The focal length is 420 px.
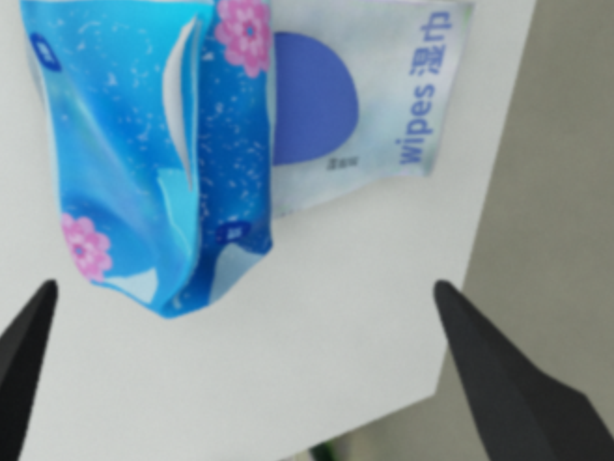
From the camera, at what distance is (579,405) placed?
97 millimetres

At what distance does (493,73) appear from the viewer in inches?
11.89

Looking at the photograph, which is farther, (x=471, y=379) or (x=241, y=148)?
(x=241, y=148)

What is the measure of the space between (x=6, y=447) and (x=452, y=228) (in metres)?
0.361

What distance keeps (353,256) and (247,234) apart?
0.153m

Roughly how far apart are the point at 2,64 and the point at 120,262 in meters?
0.104

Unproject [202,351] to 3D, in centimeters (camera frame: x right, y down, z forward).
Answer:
(-8.9, 9.7, 34.3)

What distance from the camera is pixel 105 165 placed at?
0.154 m

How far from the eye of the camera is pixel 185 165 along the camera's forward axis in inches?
5.95

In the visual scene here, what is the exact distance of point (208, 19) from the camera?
127mm

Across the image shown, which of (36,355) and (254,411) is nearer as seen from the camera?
(36,355)

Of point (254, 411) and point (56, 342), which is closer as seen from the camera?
point (56, 342)

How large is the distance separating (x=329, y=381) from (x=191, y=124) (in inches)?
14.77

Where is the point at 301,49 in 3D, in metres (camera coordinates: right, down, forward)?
(-0.005, -0.089, 0.204)

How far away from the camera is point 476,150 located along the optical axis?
342 mm

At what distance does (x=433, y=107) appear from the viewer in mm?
259

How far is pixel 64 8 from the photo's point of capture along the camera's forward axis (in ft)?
0.414
